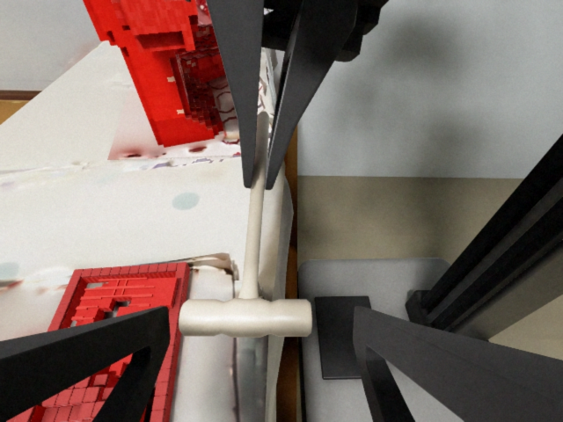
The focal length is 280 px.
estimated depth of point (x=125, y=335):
7.4 centimeters
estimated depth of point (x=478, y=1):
85.8 centimeters
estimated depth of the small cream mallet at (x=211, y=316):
9.3 centimeters
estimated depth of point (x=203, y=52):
41.8 centimeters
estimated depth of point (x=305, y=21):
9.9 centimeters
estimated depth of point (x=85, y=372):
6.0 centimeters
